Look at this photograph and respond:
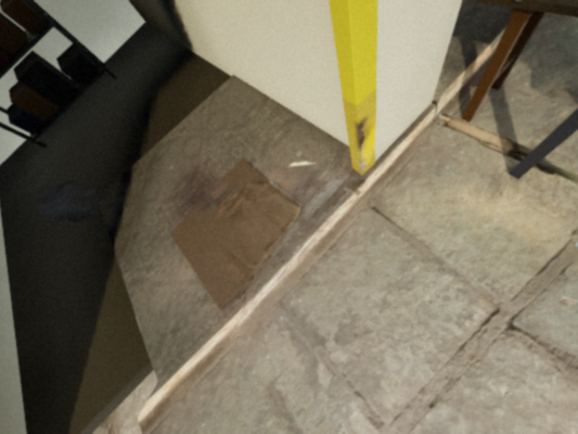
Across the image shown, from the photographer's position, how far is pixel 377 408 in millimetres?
898

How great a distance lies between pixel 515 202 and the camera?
3.060 feet

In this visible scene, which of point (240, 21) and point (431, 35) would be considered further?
point (240, 21)

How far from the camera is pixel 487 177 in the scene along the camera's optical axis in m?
1.00

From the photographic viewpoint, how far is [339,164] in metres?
1.16

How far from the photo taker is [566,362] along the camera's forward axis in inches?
29.70

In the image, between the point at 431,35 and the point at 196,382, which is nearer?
the point at 431,35

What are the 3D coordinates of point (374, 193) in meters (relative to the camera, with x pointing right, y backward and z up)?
(0.424, -1.143, 0.118)

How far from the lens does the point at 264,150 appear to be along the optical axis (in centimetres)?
136.5

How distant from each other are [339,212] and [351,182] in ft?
0.50

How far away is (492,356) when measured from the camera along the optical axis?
826 mm

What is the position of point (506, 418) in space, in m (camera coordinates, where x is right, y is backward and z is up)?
(0.733, -0.769, -0.679)

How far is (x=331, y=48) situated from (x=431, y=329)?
1095 mm

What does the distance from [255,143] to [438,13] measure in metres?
0.99

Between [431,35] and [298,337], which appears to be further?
[298,337]

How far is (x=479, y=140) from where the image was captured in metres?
1.05

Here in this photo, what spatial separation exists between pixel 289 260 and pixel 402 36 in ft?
3.02
